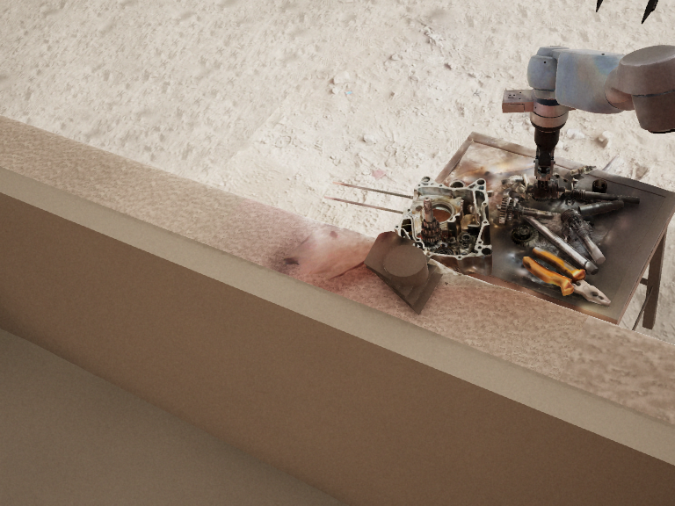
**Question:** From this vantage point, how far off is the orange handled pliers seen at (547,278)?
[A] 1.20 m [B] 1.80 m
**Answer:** [B]

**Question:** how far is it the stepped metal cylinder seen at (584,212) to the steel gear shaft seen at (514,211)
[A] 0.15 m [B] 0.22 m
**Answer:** [A]

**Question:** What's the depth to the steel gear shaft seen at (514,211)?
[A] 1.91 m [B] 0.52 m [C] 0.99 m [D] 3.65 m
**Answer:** [A]

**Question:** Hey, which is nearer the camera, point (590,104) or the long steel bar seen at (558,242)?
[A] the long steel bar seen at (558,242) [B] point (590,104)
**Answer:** [B]

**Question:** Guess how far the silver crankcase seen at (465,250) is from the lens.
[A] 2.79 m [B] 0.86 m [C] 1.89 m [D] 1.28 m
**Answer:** [C]

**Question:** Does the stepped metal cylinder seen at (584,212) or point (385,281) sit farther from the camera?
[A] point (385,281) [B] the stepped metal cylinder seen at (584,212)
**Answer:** [B]

